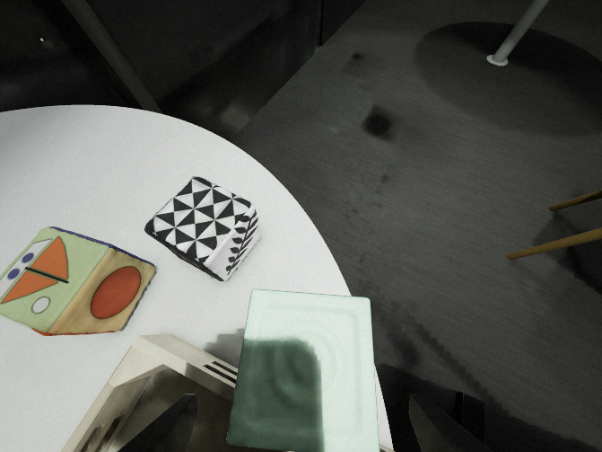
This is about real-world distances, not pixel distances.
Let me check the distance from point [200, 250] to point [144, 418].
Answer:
6.6 in
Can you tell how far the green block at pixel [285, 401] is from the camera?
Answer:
3.1 in
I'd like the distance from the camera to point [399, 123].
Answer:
55.3 in
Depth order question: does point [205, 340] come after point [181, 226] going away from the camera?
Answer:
Yes
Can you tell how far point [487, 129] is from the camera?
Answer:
54.3 in
